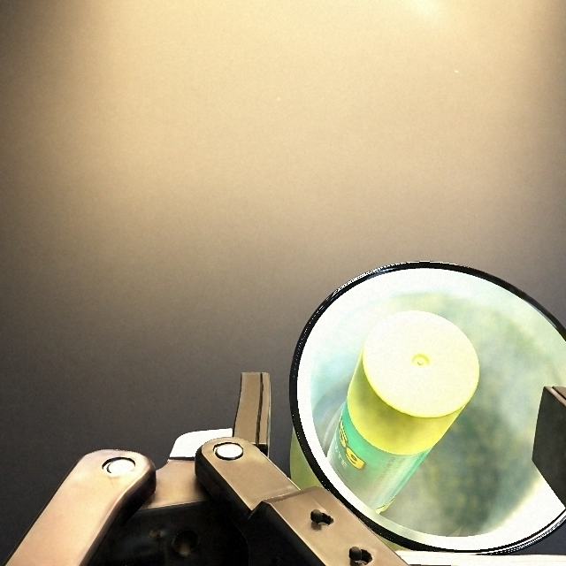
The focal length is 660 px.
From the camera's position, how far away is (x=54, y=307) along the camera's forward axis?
30.8 centimetres

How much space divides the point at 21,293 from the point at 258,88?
179mm

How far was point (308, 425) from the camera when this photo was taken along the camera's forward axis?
199 mm

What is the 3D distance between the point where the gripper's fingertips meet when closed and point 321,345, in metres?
0.049

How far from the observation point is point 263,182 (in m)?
0.352

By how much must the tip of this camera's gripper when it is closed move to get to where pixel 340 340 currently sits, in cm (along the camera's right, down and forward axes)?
(-0.9, -1.1, 6.4)

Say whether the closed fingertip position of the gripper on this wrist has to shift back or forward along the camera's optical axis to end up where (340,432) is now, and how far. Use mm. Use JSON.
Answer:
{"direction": "forward", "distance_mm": 37}

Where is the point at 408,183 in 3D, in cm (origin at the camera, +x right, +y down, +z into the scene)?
(6.8, -5.4, 35.7)

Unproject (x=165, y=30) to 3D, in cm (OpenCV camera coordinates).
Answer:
(-7.3, -15.7, 41.1)

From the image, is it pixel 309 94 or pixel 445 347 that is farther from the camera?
pixel 309 94

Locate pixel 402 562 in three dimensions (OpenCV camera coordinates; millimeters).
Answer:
(15, 36, 85)

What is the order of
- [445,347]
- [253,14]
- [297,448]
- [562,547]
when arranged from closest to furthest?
1. [445,347]
2. [297,448]
3. [562,547]
4. [253,14]

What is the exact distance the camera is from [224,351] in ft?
0.986

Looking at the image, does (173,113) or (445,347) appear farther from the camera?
(173,113)

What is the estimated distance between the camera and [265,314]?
31.1cm

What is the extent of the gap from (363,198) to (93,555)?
280 mm

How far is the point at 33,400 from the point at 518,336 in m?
0.199

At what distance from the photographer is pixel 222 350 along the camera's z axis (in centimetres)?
30.1

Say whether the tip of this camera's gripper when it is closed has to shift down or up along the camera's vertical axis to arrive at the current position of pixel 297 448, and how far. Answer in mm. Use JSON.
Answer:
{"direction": "down", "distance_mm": 24}

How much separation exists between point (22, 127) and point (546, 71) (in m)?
0.313

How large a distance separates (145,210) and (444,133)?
0.174 meters

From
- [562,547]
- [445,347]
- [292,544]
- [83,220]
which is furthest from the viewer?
[83,220]

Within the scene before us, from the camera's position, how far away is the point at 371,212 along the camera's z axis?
0.345 m

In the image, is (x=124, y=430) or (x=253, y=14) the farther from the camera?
(x=253, y=14)

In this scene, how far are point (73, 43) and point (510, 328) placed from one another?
313 mm

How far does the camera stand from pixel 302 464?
0.218 m

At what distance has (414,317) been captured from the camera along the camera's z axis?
0.571 ft
